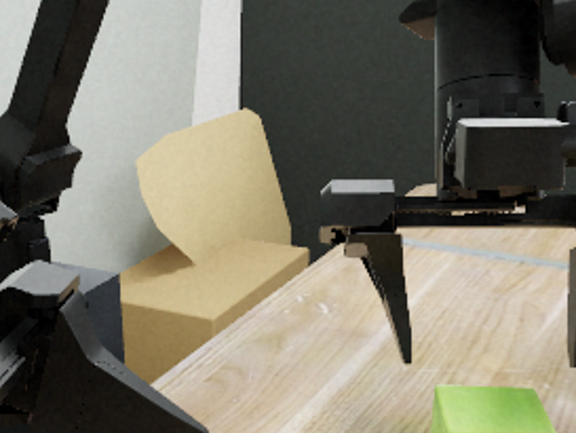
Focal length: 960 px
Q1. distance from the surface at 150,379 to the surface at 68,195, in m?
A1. 0.41 m

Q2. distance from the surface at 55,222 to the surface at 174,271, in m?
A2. 0.33 m

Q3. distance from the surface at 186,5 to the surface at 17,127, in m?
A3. 1.50 m

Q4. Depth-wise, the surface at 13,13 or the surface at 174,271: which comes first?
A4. the surface at 13,13

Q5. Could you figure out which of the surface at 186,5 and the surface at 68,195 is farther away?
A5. the surface at 186,5

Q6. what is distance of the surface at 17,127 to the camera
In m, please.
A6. 0.76 m

